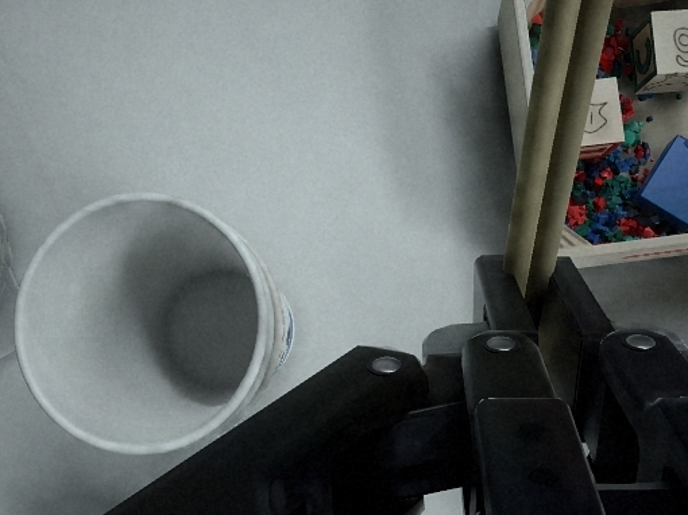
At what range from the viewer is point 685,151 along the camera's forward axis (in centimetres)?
38.2

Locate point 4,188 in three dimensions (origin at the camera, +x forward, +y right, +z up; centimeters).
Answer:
(44.0, -17.9, 3.7)

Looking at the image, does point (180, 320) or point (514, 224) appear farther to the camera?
point (180, 320)

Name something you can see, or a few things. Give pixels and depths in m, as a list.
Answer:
- blue block (681, 175): 0.380 m
- paper cup (147, 340): 0.372 m
- number block (664, 50): 0.369 m

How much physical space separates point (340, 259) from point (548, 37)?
29.6 cm

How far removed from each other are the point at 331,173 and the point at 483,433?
1.085 feet

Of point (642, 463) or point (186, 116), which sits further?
point (186, 116)

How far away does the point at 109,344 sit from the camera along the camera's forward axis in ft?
1.11

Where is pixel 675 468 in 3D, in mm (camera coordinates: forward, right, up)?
(96, 40, -25)

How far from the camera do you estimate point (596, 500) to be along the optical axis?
0.276 feet

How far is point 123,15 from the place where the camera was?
442 millimetres

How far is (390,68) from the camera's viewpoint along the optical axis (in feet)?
1.39

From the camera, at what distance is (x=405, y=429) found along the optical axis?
0.12 m

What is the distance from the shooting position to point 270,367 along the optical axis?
0.973 ft

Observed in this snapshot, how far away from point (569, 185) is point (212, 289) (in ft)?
0.88

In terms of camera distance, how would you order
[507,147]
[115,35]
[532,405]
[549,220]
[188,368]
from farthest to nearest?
[115,35] → [507,147] → [188,368] → [549,220] → [532,405]

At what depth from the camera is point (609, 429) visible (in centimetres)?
12.7

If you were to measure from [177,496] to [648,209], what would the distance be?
1.117 feet
